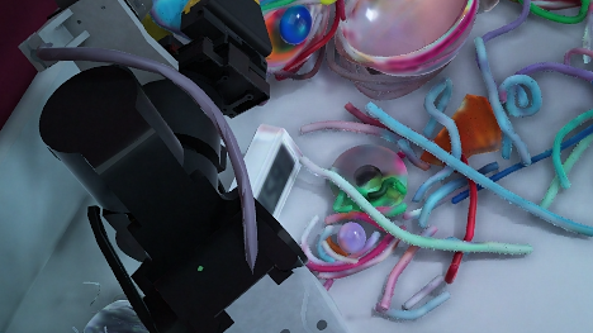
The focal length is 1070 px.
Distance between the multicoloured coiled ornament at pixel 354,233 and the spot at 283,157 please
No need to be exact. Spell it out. Eight centimetres.
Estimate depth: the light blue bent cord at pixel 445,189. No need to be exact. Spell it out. Seventy-four centimetres.
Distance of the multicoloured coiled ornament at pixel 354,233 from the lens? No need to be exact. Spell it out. Seventy-three centimetres.
